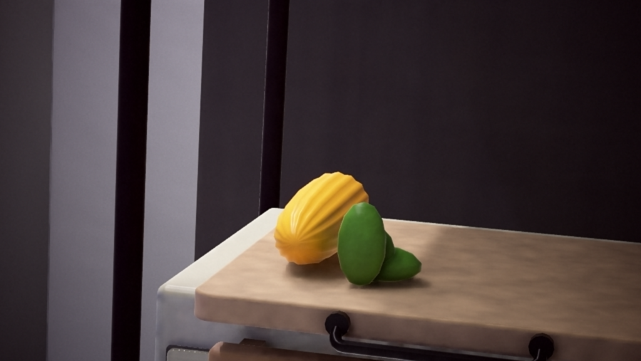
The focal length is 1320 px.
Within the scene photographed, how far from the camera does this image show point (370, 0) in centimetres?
133.1

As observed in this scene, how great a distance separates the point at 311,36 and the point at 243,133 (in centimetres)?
12.5

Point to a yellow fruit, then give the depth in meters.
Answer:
[319,224], 0.802 meters

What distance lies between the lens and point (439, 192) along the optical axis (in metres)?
1.344

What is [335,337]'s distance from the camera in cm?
73.6

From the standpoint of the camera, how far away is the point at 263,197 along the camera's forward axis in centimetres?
116.8

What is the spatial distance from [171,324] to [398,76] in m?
0.559

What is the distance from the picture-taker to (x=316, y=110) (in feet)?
4.468

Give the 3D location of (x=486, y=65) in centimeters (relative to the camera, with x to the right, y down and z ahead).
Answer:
(16.5, -11.4, 131.4)

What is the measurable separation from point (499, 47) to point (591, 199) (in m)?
0.176

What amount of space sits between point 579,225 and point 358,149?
236 mm

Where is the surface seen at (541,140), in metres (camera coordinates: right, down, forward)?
(0.219, -0.040, 1.312)

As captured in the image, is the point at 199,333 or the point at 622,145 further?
the point at 622,145

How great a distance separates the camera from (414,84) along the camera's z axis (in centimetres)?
133.4

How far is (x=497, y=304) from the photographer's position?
30.35 inches

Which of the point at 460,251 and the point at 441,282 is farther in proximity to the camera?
the point at 460,251

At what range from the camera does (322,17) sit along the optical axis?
1.346 metres

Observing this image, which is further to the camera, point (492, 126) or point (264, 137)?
point (492, 126)
